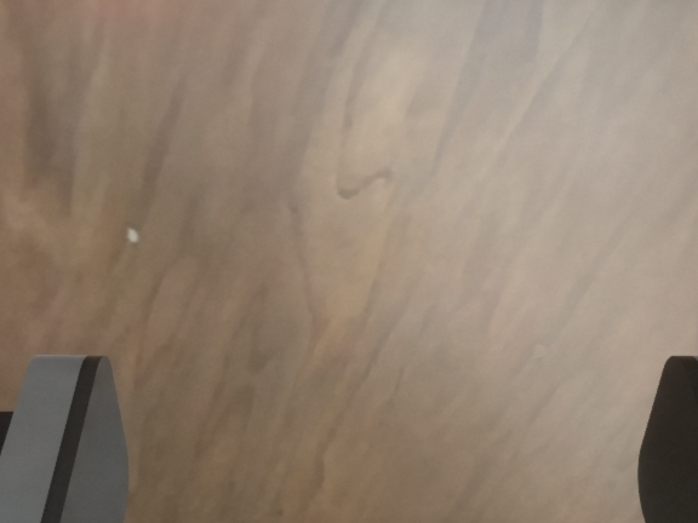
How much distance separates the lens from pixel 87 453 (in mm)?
99

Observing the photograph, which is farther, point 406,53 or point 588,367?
point 588,367

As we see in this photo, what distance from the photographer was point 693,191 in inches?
16.62

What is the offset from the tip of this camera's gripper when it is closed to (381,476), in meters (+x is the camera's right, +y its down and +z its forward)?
(0.012, 0.086, 0.415)

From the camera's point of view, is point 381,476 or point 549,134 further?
point 381,476

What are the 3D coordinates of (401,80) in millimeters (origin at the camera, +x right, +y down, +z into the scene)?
(19, -66, 396)

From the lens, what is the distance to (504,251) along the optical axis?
0.44 metres

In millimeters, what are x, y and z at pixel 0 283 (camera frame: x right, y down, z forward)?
(-147, 9, 460)

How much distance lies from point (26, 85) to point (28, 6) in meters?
0.03

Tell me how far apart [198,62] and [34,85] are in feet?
0.20

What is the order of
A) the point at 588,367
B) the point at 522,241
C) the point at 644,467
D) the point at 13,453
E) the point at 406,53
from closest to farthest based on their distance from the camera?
the point at 13,453 → the point at 644,467 → the point at 406,53 → the point at 522,241 → the point at 588,367

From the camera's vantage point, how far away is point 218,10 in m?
0.38

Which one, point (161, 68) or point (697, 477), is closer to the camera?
point (697, 477)

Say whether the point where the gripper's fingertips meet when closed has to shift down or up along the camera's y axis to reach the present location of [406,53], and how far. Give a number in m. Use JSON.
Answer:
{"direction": "up", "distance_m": 0.092}

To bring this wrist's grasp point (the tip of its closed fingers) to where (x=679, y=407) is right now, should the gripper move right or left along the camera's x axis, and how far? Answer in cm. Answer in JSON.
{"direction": "right", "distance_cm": 2.8}

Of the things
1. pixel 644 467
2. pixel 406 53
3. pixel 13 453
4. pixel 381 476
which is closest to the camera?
pixel 13 453

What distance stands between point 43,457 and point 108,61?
31.9 cm

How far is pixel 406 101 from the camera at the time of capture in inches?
15.81

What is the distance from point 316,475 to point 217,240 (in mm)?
145

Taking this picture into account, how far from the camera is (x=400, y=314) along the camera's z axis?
46.4 cm

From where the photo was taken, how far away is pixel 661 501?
11.1 centimetres

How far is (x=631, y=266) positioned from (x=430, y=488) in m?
0.16

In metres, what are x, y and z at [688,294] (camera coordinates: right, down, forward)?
(0.140, 0.014, 0.453)

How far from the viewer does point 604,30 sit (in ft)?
1.25

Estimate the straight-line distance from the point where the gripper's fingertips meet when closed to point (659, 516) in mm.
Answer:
29

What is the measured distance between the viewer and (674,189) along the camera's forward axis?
422 mm

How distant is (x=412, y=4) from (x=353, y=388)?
7.29 inches
